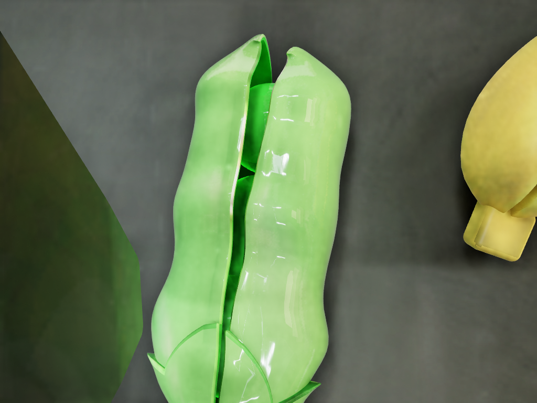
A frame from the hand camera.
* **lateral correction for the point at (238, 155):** Left.
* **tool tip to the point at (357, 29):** 3 inches.
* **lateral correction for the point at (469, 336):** Right.
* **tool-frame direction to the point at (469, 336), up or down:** Down.
